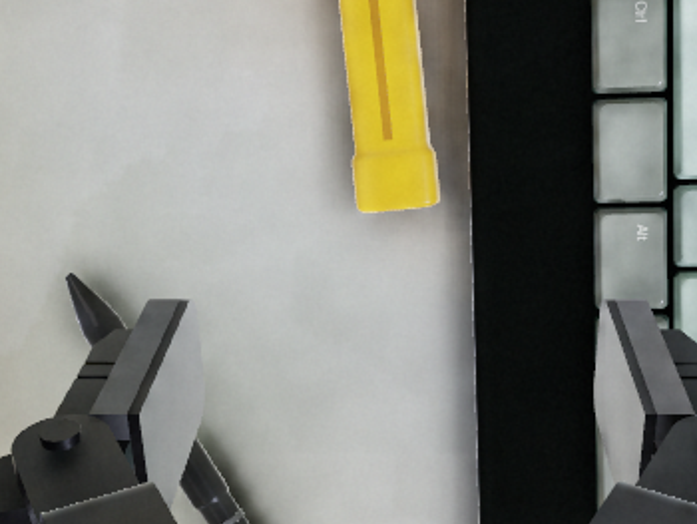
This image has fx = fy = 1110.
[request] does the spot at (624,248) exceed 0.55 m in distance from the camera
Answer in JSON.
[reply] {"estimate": false}
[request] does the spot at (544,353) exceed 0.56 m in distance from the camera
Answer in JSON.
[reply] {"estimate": false}
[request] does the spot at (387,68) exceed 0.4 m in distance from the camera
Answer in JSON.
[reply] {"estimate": false}
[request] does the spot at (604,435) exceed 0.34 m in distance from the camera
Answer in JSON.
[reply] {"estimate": false}
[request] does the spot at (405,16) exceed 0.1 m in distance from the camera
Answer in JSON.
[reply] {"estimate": true}
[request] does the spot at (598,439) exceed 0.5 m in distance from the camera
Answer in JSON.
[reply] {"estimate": false}
